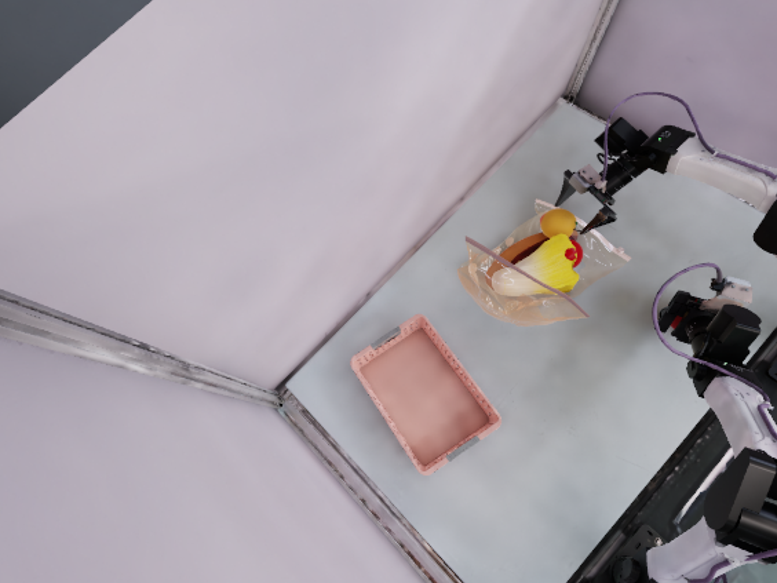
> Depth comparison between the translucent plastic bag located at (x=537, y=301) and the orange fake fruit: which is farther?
The orange fake fruit.
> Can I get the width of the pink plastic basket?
Around 8.4 in.
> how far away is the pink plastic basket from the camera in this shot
Around 43.6 in.
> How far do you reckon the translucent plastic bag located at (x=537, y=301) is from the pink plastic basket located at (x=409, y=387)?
Around 15.7 in.
